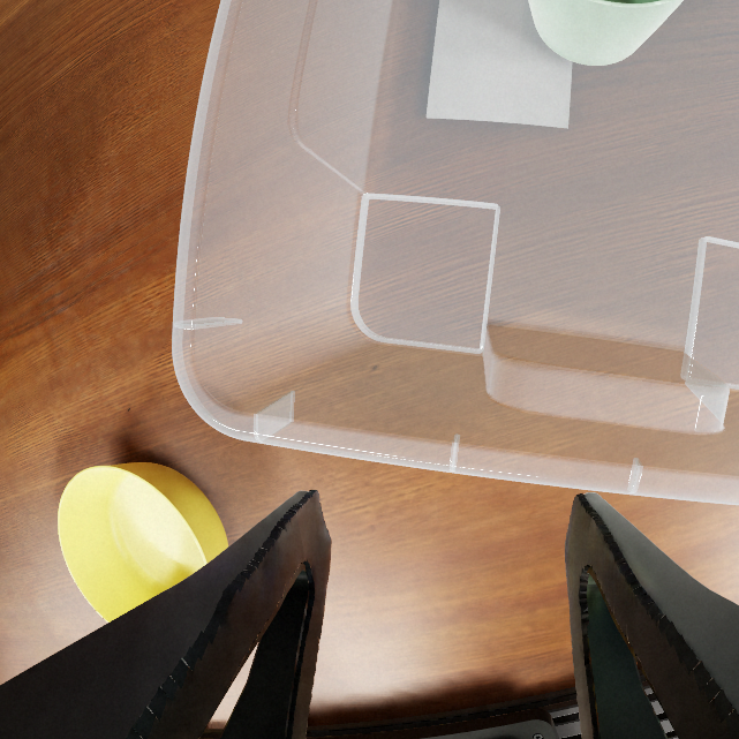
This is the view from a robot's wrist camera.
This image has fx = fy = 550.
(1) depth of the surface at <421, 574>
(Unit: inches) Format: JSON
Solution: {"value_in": 11.7}
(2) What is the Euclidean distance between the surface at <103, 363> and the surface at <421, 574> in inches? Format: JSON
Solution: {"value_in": 9.4}
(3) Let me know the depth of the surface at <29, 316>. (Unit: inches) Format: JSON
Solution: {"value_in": 13.7}
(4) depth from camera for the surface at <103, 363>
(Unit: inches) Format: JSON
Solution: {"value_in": 13.2}
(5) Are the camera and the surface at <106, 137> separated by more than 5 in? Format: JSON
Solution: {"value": true}
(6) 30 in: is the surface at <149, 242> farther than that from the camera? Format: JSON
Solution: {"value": false}
